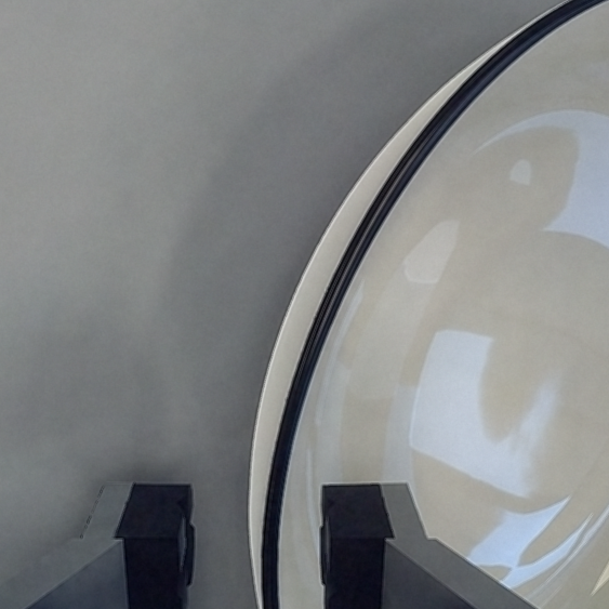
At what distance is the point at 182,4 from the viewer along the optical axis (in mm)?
107

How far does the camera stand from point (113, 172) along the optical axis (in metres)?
0.108

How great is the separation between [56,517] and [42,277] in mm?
44

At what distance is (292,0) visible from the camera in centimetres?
11.7

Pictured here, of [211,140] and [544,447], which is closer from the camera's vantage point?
[211,140]

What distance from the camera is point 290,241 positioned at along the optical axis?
0.130m

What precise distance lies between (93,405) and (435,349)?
72 millimetres

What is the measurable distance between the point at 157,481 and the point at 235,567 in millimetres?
31

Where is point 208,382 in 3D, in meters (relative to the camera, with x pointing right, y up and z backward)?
(-0.018, -0.015, -0.128)

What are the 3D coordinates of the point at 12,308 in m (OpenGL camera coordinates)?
(-0.046, -0.001, -0.104)

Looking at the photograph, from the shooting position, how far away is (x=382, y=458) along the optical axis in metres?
0.145

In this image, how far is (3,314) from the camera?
0.104 meters

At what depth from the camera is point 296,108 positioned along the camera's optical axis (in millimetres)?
123

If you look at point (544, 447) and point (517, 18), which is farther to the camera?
point (544, 447)

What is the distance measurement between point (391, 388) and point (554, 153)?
0.064 m

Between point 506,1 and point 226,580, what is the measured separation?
137mm

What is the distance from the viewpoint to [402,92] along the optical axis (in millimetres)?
136

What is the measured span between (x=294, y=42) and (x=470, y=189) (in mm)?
47

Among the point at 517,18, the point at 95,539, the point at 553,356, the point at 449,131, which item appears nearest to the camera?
the point at 95,539

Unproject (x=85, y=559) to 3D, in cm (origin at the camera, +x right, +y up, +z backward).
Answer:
(-3.0, -3.6, -9.2)

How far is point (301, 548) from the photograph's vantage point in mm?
136

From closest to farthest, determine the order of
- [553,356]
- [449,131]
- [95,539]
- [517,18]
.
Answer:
[95,539] < [449,131] < [517,18] < [553,356]

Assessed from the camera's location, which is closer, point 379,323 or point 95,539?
point 95,539
